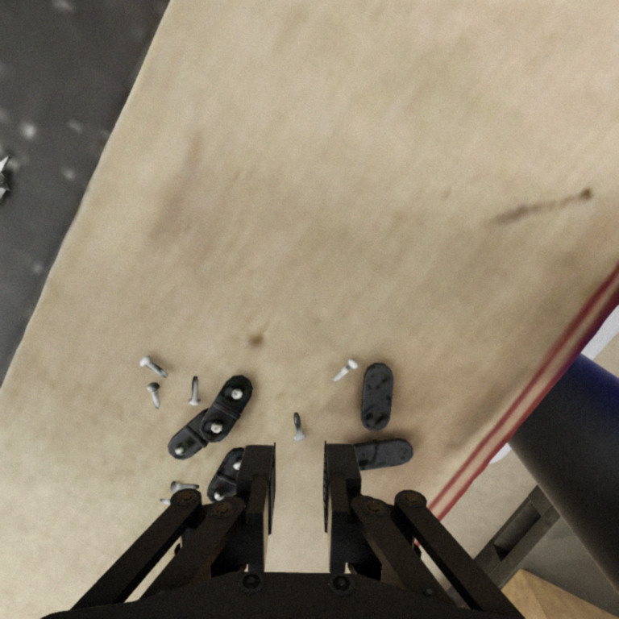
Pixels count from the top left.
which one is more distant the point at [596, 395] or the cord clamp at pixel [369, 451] point at [596, 395]
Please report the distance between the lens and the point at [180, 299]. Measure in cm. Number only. 14.7
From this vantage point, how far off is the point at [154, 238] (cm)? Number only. 14.1
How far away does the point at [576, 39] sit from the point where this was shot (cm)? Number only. 12.6
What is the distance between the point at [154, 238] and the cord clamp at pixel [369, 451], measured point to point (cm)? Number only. 9.7
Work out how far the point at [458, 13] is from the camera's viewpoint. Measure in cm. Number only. 12.4
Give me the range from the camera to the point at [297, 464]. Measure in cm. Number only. 16.4
